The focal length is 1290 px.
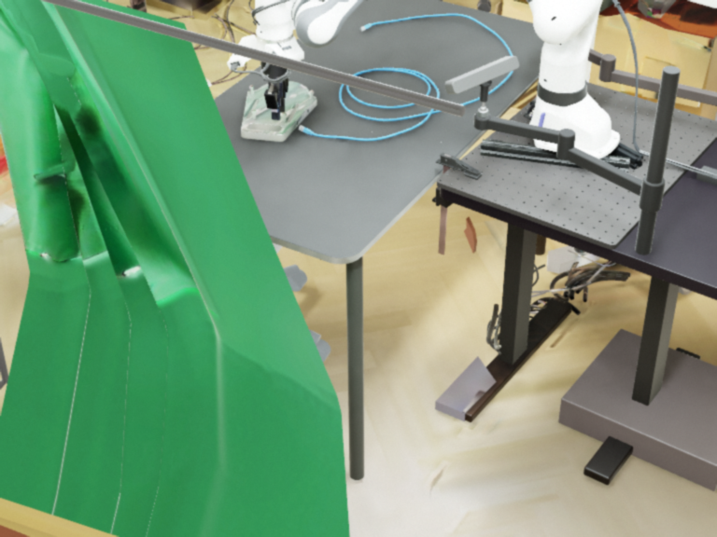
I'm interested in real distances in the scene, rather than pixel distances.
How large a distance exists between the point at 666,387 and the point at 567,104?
888 mm

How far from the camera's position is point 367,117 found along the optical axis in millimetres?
3343

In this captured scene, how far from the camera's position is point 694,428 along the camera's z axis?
10.986 ft

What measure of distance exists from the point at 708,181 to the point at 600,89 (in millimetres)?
480

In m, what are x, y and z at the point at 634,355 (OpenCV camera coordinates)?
(0.767, 0.243, 3.584)

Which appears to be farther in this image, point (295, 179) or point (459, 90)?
point (295, 179)

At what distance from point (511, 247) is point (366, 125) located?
504mm

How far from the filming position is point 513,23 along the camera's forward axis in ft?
12.491

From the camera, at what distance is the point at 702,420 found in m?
3.371

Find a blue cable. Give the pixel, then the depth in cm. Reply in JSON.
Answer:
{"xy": [391, 135], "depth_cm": 326.6}

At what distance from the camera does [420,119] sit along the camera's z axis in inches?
131.91

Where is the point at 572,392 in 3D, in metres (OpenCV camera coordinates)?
(0.576, 0.333, 3.464)

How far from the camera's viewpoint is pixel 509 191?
3.039 m

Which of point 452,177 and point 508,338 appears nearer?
point 452,177

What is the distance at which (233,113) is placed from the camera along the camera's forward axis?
11.091 ft

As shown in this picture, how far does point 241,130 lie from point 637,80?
98.6 cm

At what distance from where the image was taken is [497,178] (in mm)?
3086

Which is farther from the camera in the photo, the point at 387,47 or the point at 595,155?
the point at 387,47
